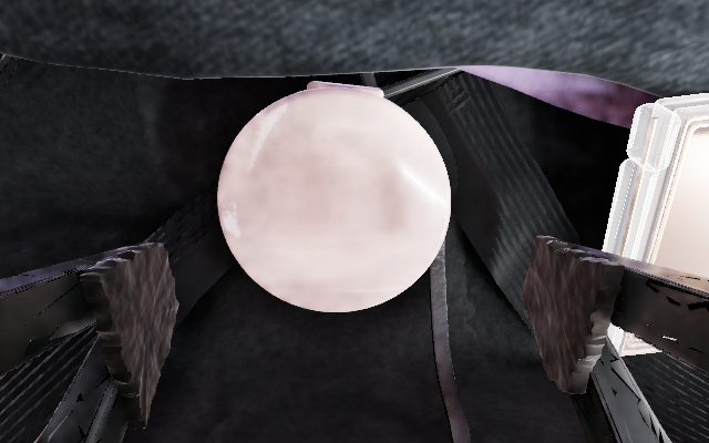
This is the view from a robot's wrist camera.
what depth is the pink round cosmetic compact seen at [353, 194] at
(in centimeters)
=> ~11.2 cm.
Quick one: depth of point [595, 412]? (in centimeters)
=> ~7.7 cm.
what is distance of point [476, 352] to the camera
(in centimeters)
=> ~13.1 cm.
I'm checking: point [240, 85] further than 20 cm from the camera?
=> No.
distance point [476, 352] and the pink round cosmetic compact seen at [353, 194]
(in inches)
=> ~2.3 in.
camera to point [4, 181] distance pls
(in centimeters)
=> ~12.5 cm.
